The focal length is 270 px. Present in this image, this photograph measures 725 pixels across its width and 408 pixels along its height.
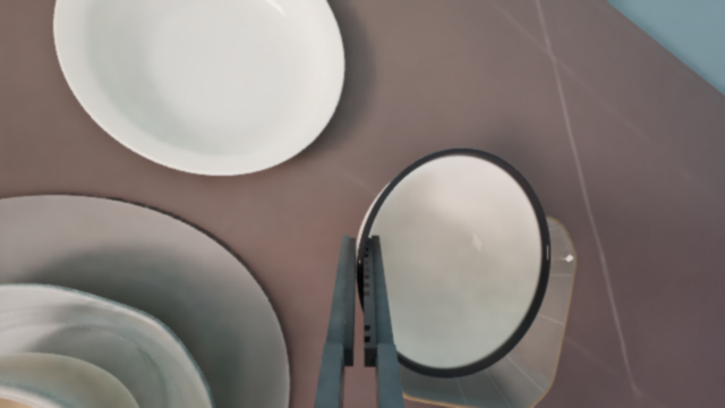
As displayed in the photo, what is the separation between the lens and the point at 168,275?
0.23m

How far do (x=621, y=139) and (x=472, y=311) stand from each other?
392 millimetres

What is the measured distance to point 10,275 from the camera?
0.20m

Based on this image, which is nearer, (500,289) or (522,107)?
(500,289)

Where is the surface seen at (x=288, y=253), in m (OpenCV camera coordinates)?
(-0.069, 0.046, 0.255)

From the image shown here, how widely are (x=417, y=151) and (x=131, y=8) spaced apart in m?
0.27

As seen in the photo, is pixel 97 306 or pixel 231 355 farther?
pixel 231 355

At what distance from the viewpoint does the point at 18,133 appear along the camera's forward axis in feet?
0.67

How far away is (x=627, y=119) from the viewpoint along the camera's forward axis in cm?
38.7

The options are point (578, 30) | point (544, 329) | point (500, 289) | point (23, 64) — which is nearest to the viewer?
point (500, 289)

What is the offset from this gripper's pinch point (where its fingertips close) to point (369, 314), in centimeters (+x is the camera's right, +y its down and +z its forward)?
(0.3, 1.9, -3.8)

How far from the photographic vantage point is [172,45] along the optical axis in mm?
228

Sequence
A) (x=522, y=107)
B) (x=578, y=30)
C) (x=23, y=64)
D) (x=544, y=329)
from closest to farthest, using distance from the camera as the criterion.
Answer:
1. (x=23, y=64)
2. (x=544, y=329)
3. (x=522, y=107)
4. (x=578, y=30)

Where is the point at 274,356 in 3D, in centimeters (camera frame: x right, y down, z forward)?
(-7.9, 13.6, 24.5)

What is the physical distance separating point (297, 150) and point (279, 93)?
0.219 ft

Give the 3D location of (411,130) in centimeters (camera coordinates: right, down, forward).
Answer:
(5.3, -7.8, 29.4)

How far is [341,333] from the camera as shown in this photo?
0.300 ft

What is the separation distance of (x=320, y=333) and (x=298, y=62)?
0.834 feet

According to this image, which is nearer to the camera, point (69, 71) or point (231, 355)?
point (69, 71)

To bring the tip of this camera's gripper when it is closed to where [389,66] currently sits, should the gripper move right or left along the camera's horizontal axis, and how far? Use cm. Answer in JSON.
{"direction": "right", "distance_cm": 2.9}

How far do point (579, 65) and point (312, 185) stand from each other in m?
0.39

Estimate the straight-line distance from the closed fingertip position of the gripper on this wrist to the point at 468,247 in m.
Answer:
0.09

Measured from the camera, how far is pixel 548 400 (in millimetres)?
333

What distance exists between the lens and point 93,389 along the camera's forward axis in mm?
153

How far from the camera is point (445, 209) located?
185 mm

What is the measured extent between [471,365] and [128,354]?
0.788ft

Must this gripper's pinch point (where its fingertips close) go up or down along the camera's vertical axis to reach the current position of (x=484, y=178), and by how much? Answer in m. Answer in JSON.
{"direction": "up", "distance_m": 0.036}
